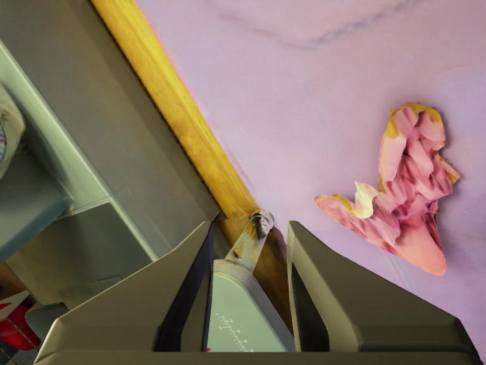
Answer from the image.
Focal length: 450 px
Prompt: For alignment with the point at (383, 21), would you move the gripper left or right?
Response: Right

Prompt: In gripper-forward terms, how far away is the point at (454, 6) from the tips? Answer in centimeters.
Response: ~14.1 cm

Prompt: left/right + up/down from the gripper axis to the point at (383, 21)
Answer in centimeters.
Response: 8.0 cm to the right, then 4.2 cm up

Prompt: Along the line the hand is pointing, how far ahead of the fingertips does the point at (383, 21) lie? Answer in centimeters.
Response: ~15.3 cm

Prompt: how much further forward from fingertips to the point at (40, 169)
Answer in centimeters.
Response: ~13.9 cm

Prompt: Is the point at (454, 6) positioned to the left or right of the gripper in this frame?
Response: Right

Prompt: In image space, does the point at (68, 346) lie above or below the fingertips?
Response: Below

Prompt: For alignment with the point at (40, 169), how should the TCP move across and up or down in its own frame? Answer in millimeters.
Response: 136 mm to the left, then 49 mm down

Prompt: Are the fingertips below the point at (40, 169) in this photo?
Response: Yes

